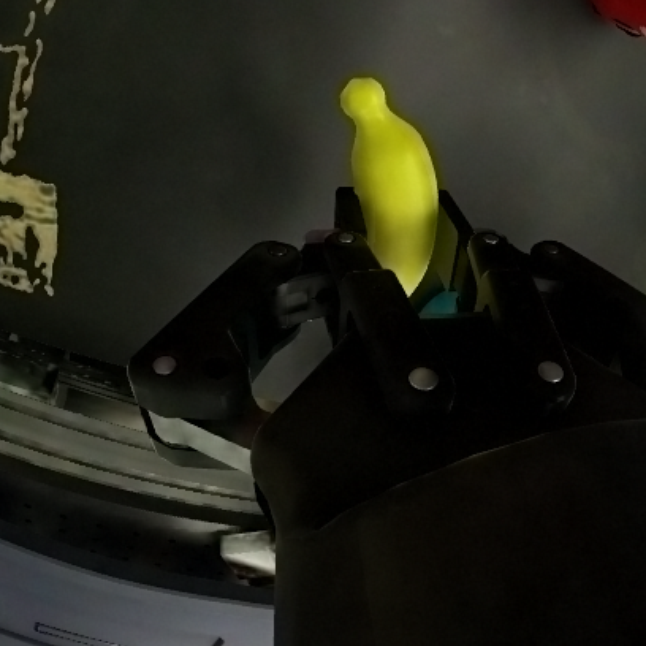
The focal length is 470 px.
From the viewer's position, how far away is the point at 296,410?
0.082 m

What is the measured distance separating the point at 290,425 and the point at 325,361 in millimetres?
18

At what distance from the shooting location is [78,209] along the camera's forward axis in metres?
0.215

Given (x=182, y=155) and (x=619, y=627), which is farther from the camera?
(x=182, y=155)

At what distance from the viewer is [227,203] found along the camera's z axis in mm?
228

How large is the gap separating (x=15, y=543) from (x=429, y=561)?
9.83 inches

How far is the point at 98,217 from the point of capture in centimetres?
22.0

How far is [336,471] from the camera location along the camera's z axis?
0.237ft

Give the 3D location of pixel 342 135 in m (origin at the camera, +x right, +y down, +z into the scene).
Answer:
(0.010, -0.091, 0.215)

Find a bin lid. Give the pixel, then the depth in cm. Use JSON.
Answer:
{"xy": [209, 632], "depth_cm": 28.3}

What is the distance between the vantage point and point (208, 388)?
0.269 feet

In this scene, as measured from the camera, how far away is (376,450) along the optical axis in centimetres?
7.5

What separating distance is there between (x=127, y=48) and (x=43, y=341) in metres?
0.190

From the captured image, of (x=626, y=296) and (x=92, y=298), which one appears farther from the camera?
(x=92, y=298)

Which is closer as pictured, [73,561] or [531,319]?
[531,319]

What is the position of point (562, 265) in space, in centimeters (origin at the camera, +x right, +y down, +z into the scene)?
(6.6, -1.4, 11.7)

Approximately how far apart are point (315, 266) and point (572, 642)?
0.349 ft

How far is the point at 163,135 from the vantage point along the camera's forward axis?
200mm
